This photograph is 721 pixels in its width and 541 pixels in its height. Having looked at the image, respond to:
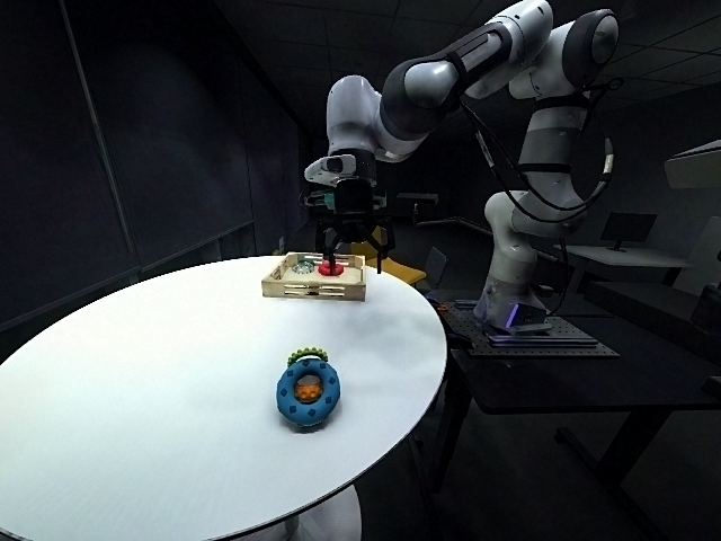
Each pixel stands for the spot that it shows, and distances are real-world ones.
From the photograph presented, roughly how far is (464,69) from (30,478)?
75.7cm

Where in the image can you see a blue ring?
[331,380]

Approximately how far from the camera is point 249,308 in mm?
645

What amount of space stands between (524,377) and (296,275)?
2.414ft

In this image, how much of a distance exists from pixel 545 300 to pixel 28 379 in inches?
59.58

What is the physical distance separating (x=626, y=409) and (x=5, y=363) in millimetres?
1263

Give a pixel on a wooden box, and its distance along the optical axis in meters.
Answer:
(355, 277), 0.871 meters

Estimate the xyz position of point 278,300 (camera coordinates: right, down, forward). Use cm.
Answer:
(-23.6, 8.6, 69.3)

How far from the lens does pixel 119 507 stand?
257mm

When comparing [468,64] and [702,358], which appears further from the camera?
[702,358]

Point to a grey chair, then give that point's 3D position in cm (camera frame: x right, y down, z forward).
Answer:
(439, 260), at (72.5, -8.7, 218.9)

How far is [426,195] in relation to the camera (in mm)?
962

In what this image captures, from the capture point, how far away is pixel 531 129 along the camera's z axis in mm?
595

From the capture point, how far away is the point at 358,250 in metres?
1.813

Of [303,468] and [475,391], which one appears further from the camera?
[475,391]

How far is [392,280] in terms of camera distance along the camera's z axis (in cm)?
87.6

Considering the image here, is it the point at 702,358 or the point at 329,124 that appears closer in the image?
the point at 329,124

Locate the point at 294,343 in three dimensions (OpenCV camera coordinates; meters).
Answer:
(-0.143, 0.158, 0.521)

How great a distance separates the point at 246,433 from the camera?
0.336 metres

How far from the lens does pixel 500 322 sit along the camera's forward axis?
28.11 inches
